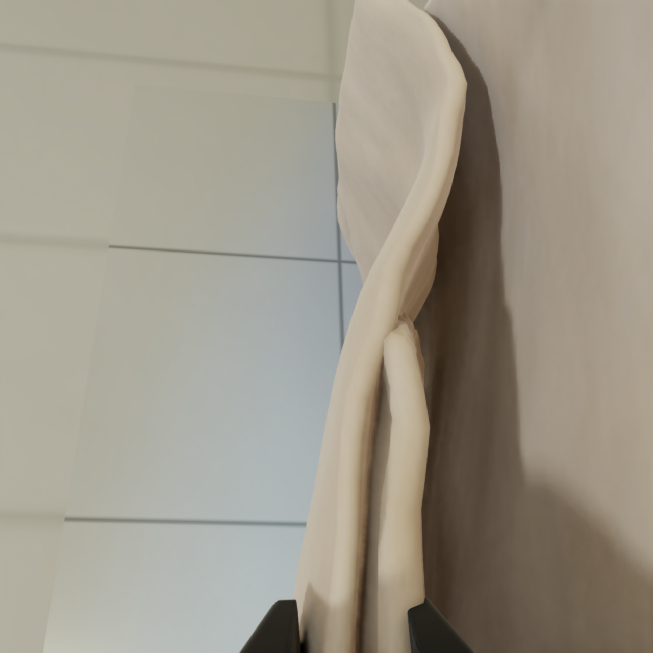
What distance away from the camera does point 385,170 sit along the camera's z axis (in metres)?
0.277

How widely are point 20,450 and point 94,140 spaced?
0.330 m

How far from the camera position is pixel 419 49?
0.740 feet

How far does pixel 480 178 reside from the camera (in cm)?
22.5

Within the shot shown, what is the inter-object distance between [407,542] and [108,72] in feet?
2.662

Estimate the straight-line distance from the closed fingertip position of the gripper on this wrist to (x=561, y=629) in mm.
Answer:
33

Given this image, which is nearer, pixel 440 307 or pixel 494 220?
pixel 494 220

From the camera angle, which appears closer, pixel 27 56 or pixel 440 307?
pixel 440 307

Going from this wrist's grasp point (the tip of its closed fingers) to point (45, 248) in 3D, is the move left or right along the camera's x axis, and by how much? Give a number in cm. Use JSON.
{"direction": "left", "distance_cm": 25.7}

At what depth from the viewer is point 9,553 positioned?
0.554 meters

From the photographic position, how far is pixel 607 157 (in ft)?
0.407

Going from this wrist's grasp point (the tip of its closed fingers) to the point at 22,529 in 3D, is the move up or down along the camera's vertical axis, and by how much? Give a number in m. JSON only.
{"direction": "down", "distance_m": 0.104}

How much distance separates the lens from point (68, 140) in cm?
76.5

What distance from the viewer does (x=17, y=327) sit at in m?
0.649

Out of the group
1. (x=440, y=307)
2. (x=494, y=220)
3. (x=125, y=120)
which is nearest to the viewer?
(x=494, y=220)

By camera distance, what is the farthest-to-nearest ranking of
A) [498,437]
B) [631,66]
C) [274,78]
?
[274,78] > [498,437] > [631,66]

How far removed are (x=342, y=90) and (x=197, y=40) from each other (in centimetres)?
62.6

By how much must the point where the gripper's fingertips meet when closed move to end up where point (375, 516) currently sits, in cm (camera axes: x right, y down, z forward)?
(0.4, -1.6, 0.3)

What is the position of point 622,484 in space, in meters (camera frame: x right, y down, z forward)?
(0.041, 0.022, 0.107)

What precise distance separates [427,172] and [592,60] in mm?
49

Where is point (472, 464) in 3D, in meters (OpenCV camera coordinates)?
(0.037, 0.035, 0.194)

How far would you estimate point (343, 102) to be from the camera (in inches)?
12.00

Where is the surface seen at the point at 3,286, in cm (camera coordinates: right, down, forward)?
(-28.0, -3.4, 66.8)

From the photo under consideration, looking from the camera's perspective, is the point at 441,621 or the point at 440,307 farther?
the point at 440,307

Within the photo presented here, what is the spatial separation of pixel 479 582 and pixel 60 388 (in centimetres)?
52.3

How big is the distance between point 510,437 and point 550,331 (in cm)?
2.7

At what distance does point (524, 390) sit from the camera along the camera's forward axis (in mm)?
155
